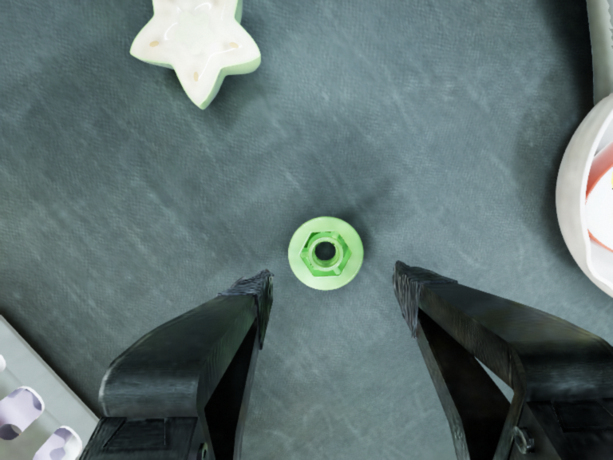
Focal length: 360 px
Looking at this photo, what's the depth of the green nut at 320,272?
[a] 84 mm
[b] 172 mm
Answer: b
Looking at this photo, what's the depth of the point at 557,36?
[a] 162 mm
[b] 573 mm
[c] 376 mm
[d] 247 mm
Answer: a
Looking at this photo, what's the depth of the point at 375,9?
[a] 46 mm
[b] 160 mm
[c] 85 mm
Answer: b
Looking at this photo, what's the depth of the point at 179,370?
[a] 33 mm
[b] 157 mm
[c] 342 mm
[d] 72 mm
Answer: d
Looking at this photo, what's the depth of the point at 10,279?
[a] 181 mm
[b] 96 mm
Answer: a
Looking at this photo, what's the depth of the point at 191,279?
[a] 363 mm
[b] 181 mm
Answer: b
